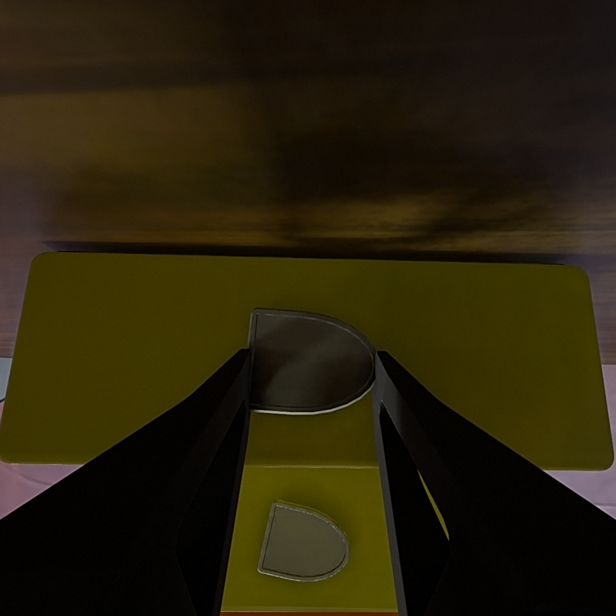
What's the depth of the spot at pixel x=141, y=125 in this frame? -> 3.0 inches.
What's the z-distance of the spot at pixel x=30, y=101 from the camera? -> 2.8 inches.
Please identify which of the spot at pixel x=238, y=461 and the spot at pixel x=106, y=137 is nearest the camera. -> The spot at pixel x=106, y=137.
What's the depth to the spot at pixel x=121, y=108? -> 2.8 inches.
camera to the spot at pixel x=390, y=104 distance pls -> 2.7 inches.
